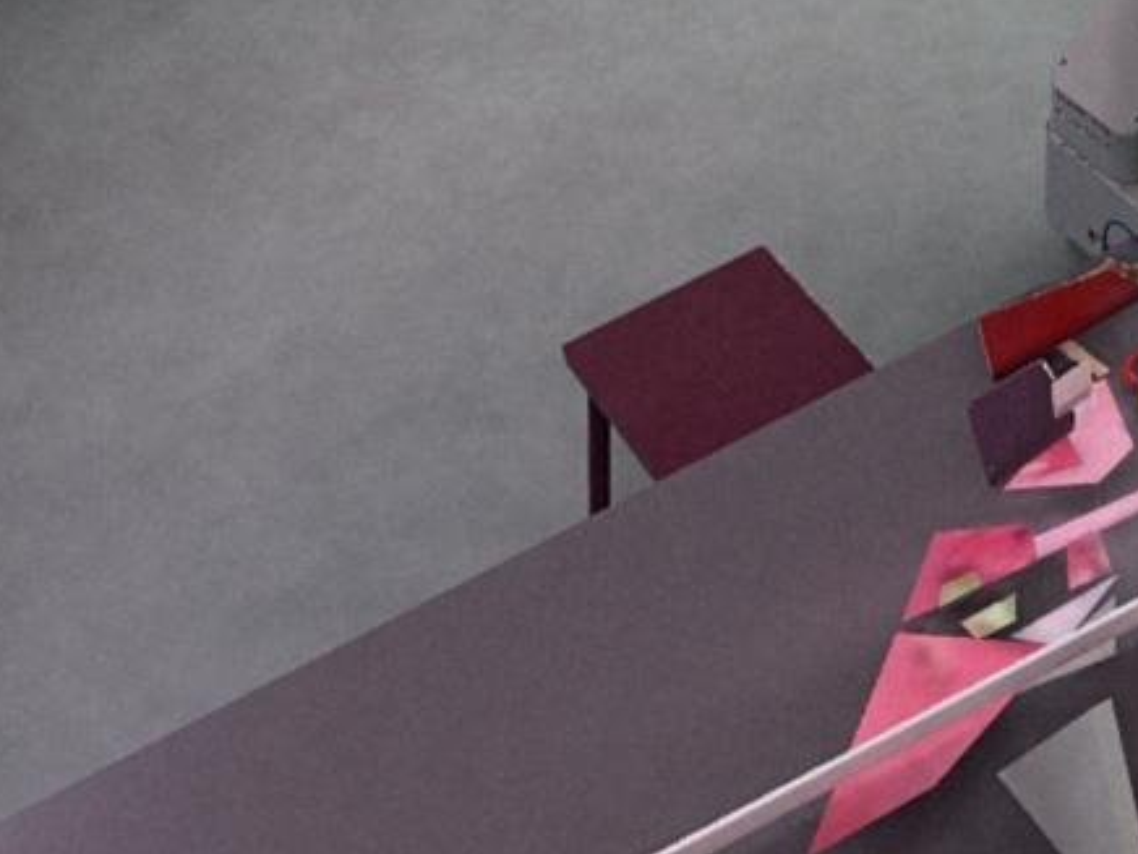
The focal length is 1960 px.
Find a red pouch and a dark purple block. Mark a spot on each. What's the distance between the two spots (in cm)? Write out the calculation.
Red pouch: pixel (1011, 330), depth ≈ 229.5 cm
Dark purple block: pixel (1016, 434), depth ≈ 218.4 cm
Difference across the image ≈ 12.7 cm
Depth difference = 229.5 - 218.4 = 11.1 cm
Total distance = √(difference across the image² + depth difference²) = √(12.7² + 11.1²) = 16.9 cm
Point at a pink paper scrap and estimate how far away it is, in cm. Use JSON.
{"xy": [953, 549], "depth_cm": 214.2}
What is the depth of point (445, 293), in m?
3.606
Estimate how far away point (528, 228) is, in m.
3.671
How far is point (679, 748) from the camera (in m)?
2.060
